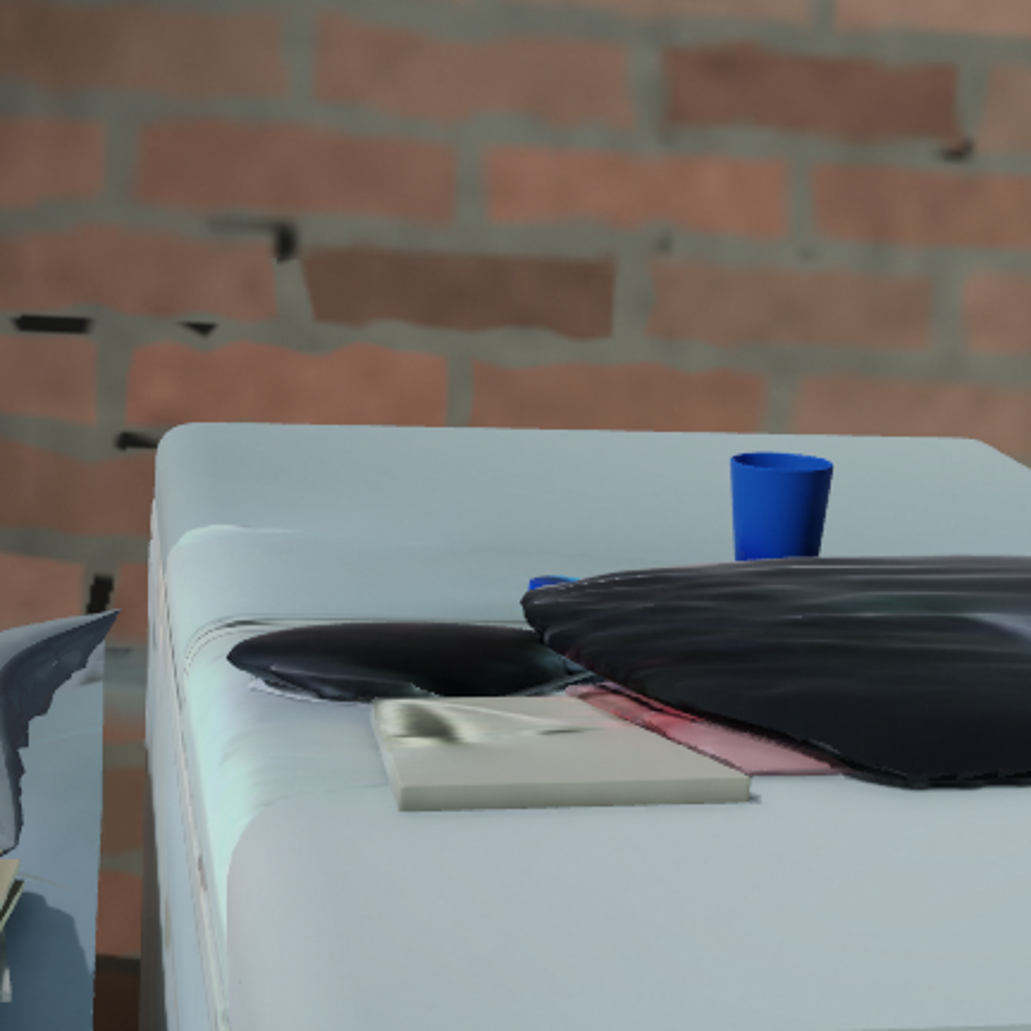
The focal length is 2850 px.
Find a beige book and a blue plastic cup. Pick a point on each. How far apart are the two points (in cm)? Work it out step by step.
Beige book: at (445, 755), depth: about 109.2 cm
Blue plastic cup: at (783, 485), depth: about 144.6 cm
Gap in the image plane: about 15.7 cm
Depth gap = 144.6 - 109.2 = 35.4 cm
Total distance = sqrt(gap in the image plane^2 + depth gap^2) = sqrt(15.7^2 + 35.4^2) = 38.7 cm
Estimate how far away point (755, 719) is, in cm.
114.5
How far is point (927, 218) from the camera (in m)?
2.155
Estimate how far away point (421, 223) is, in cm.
208.4
